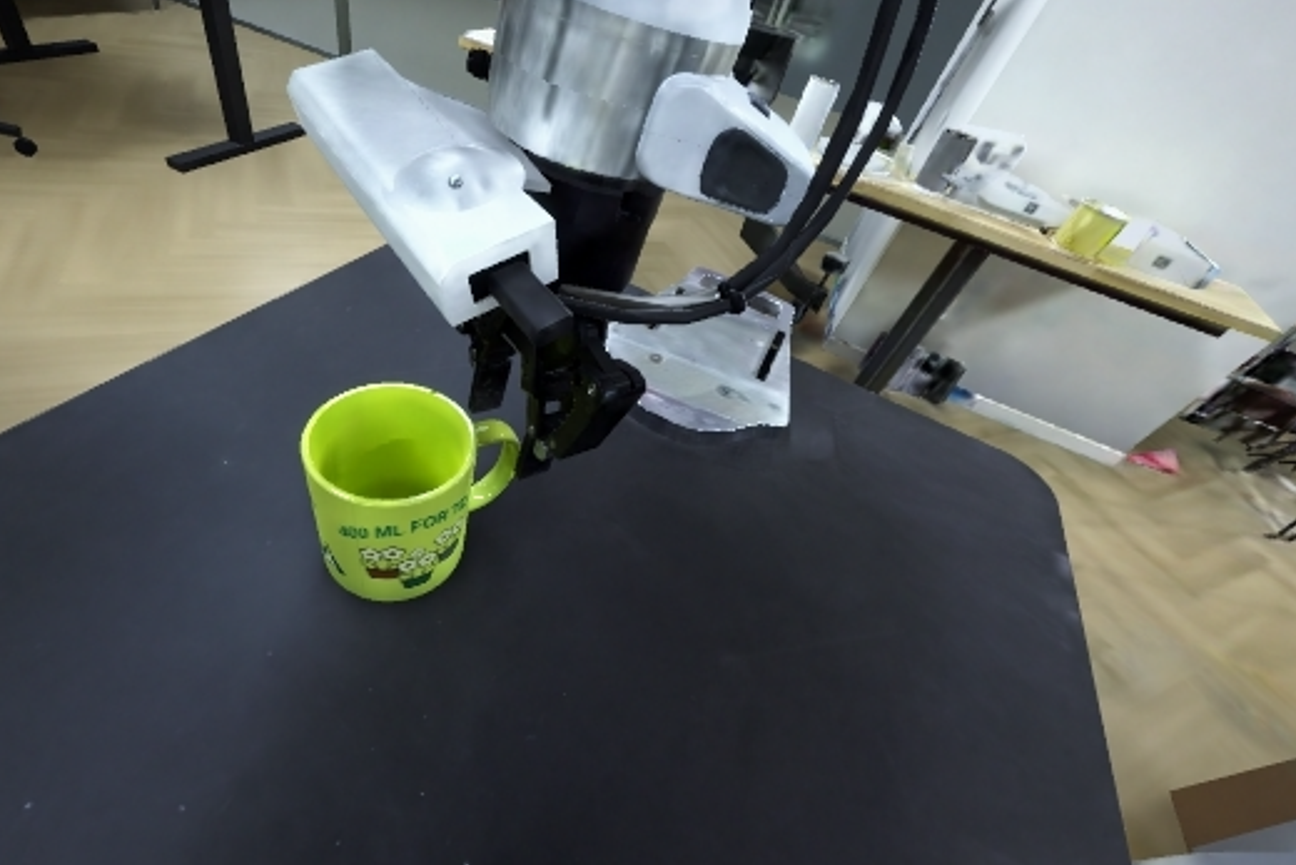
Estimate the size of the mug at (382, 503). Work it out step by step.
Real span ≈ 12.1 cm
Edges: (342, 585), (438, 393)
Span in the image = sqrt((438 - 342)^2 + (585 - 393)^2) = 215 px
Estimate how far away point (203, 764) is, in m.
0.26
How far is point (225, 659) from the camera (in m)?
0.29
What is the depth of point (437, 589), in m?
0.34
